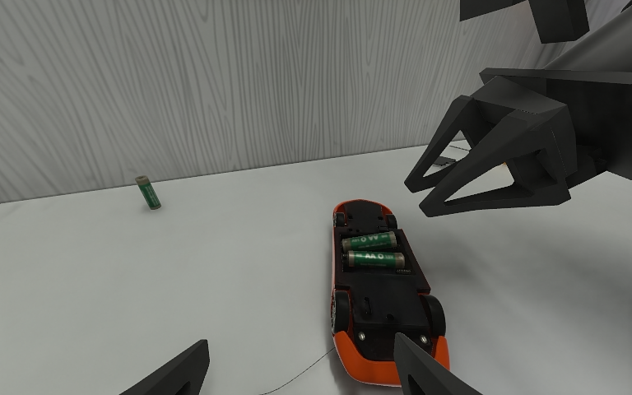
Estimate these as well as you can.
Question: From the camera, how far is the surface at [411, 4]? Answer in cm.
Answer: roughly 37.6 centimeters

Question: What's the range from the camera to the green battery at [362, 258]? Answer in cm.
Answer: roughly 18.3 centimeters

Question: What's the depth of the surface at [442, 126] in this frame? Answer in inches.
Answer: roughly 6.5 inches

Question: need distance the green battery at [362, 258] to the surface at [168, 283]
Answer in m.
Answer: roughly 0.185 meters

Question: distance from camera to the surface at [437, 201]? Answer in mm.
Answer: roughly 151 millimeters

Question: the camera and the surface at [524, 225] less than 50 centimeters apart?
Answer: yep

